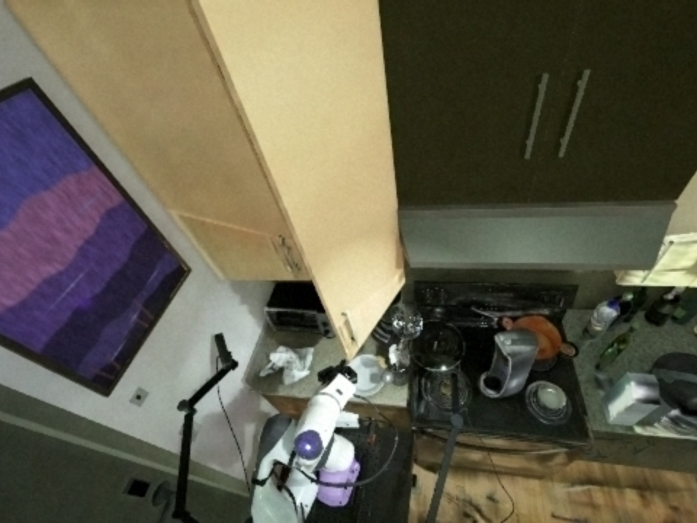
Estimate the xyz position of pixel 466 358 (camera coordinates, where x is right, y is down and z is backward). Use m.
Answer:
(0.606, 0.491, -1.612)

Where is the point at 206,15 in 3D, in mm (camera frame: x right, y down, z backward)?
(-176, -310, -426)

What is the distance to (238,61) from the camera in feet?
1.569

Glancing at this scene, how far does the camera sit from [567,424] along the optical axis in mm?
1329

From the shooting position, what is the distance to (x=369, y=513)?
1.369 m

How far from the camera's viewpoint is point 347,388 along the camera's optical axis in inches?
34.19

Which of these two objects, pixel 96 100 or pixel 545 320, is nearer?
pixel 96 100

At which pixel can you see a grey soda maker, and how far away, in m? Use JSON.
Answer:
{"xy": [516, 345], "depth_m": 1.193}

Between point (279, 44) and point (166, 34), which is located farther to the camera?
point (166, 34)

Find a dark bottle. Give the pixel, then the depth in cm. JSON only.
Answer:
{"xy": [661, 307], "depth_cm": 147.6}

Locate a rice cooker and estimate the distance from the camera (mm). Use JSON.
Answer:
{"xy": [683, 382], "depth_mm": 1176}

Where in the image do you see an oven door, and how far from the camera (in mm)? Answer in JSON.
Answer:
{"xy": [526, 458], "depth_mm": 1541}

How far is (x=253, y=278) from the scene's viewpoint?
150.5cm

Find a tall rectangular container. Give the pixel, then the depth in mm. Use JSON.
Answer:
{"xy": [639, 391], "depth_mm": 1162}

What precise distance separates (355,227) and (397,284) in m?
0.463

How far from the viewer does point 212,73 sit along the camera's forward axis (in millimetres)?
839

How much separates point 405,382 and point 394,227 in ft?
3.002

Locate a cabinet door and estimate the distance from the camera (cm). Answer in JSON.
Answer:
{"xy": [298, 137], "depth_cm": 61.4}

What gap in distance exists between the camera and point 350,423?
92.1cm

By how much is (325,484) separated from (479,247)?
2.536 ft

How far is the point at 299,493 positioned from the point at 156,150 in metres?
1.187

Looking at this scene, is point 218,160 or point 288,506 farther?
point 218,160

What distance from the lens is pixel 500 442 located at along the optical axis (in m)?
1.419
